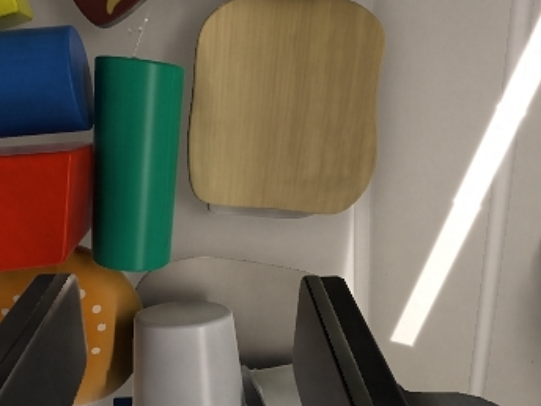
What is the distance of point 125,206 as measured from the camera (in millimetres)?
137

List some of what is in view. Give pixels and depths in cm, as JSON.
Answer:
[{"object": "coffee pod", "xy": [200, 361], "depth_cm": 14.0}, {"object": "red toy block", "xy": [52, 211], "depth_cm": 12.1}, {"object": "green toy cylinder", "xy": [126, 167], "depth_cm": 13.5}, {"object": "blue toy cylinder", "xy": [36, 71], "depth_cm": 12.4}]

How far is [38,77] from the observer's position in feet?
0.407

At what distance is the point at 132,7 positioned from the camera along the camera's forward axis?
0.146m

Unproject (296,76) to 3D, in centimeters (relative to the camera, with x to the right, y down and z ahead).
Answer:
(0.7, -3.9, 15.5)

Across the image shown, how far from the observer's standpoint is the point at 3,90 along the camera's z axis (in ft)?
0.404

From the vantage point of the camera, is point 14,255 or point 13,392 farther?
point 14,255

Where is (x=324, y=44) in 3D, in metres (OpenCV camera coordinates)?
(0.016, -0.048, 0.155)

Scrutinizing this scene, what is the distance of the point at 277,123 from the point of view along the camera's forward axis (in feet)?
0.516

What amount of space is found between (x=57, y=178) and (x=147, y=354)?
0.062 metres

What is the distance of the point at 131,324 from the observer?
0.158 m

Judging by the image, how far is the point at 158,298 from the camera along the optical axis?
17.1cm

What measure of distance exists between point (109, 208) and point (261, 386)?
80 millimetres

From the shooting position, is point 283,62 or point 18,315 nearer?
point 18,315

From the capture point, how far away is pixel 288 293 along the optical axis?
18.0cm

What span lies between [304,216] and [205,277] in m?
0.044

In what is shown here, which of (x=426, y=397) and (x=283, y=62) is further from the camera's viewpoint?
(x=283, y=62)

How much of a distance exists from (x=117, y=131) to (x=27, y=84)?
1.03 inches
